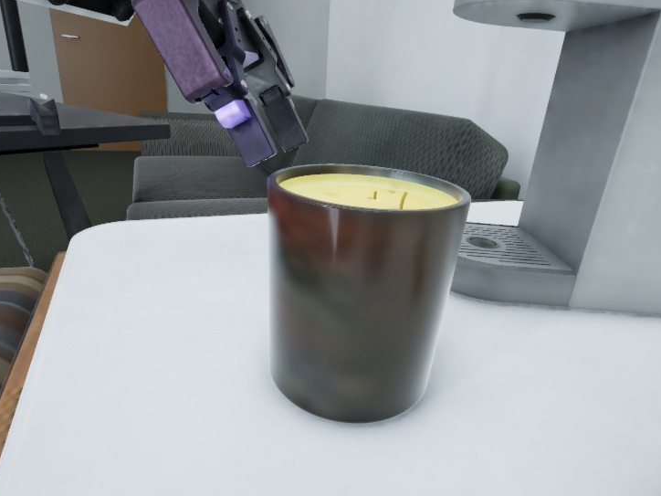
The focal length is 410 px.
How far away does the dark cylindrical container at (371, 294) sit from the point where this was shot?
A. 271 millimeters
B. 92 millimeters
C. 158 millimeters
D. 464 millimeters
C
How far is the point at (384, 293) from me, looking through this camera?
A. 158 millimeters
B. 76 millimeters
A
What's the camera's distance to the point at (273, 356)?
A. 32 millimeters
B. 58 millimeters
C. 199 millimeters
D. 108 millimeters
C
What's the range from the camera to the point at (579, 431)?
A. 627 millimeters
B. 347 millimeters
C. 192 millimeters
C
